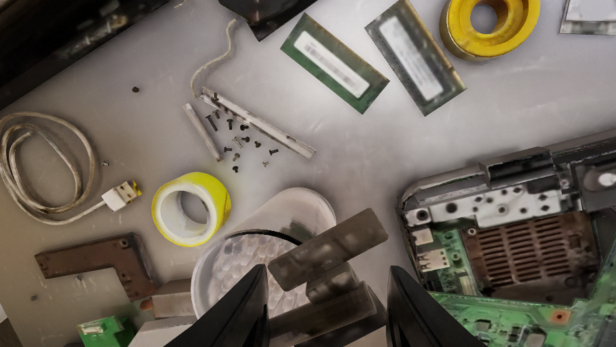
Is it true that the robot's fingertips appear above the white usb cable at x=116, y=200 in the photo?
No.
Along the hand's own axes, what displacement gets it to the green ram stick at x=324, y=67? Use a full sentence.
Using the gripper's own axes, the move from the fingertips to the green ram stick at x=324, y=67 is 0.1 centimeters to the left, 6.2 centimeters up and 11.2 centimeters forward.
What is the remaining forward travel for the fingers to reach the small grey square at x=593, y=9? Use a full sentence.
The fingertips would draw level with the small grey square at x=593, y=9 after a forward move of 10.0 centimeters.
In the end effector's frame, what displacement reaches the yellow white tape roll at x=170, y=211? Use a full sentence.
In the gripper's frame, the offset from the fingertips to the yellow white tape roll at x=170, y=211 is 11.2 centimeters to the left, 3.8 centimeters down and 9.7 centimeters forward.
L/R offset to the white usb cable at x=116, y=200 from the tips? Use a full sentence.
Taken left-right from the claw, the white usb cable at x=116, y=200 is located 15.9 centimeters to the left.
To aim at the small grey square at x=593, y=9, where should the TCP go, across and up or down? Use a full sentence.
For the TCP to aim directly at the small grey square at x=593, y=9, the required in-plane correction is 14.5 centimeters to the right and 9.3 centimeters up.
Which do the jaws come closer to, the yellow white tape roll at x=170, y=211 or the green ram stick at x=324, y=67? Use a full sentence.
Weighing the yellow white tape roll at x=170, y=211 against the green ram stick at x=324, y=67, the one closer to the hand is the green ram stick.
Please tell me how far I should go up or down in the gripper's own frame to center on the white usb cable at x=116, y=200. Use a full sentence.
The up/down offset of the white usb cable at x=116, y=200 from the tool axis, in gripper coordinates, is 3.6 centimeters down.
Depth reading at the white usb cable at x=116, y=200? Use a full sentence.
The white usb cable at x=116, y=200 is at a depth of 20.9 centimeters.
